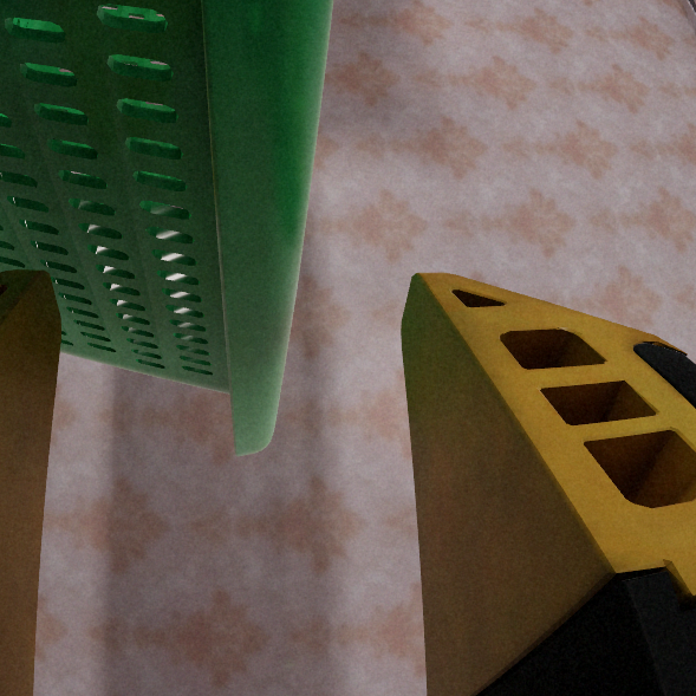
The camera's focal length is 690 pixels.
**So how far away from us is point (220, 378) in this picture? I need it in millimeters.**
Approx. 166 millimeters

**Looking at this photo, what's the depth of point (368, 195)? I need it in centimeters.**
Approx. 51.8 centimeters

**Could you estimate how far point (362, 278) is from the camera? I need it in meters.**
Approx. 0.494 meters

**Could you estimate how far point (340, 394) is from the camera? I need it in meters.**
Approx. 0.464 meters

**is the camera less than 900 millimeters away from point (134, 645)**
Yes

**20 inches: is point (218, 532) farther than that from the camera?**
No

